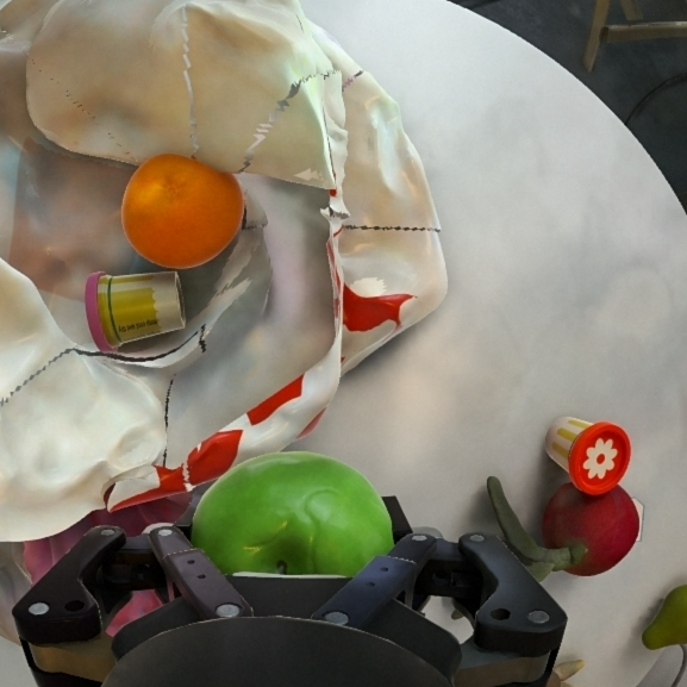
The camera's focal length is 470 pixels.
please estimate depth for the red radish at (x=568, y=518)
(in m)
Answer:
0.297 meters
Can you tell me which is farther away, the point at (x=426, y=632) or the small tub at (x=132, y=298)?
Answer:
the small tub at (x=132, y=298)
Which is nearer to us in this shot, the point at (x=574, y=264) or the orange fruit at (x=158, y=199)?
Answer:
the orange fruit at (x=158, y=199)
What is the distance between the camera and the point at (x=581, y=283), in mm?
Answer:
330 millimeters
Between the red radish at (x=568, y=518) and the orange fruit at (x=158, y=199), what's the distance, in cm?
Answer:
34.0 centimeters
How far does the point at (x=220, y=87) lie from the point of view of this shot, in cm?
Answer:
20.8 centimeters
